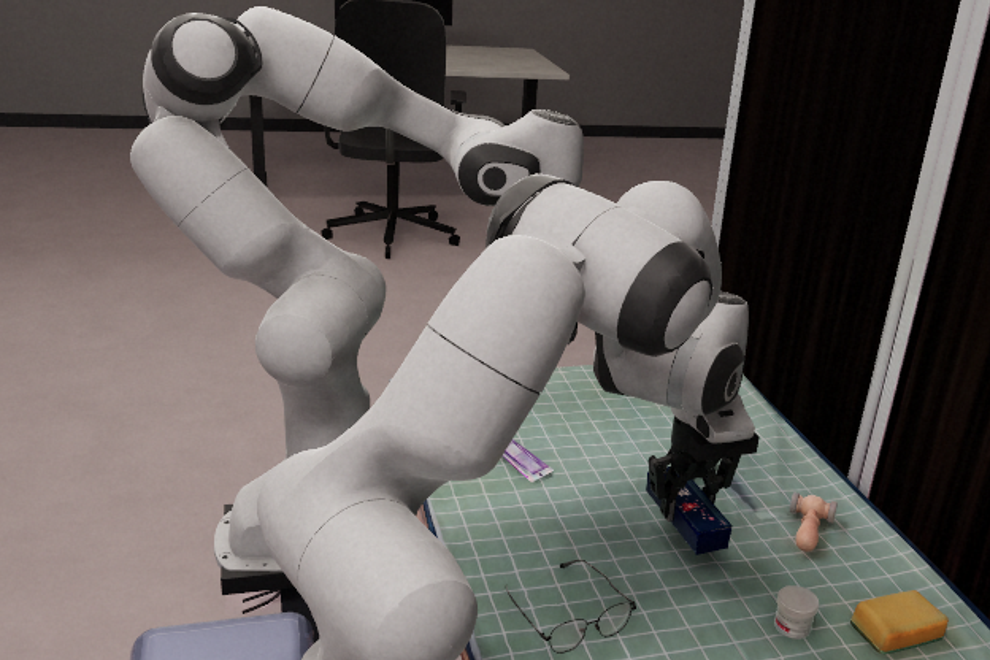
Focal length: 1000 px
(1) So how long's the yellow sponge? Use meters. No need to be exact. Leave out the unit.
Solution: 0.1
(2) Please check if the yellow sponge's width goes beyond 0.2m.
Solution: no
(3) How much distance lies between the blue box @ x=700, y=537 and the t-shaped toy @ x=801, y=505, point to point? Use meters. No need to be exact. Leave out the unit.
Solution: 0.3
